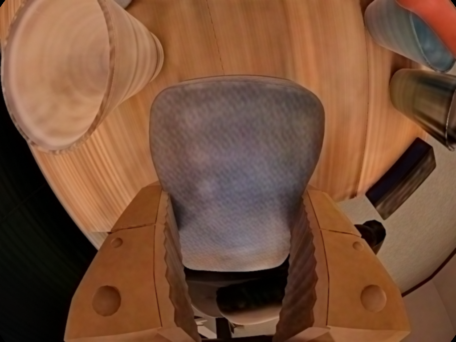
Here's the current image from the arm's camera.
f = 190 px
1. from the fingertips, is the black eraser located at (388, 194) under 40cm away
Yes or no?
Yes.
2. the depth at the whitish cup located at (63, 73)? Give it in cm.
Approximately 9.6cm.
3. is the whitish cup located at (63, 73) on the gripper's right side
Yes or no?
No.
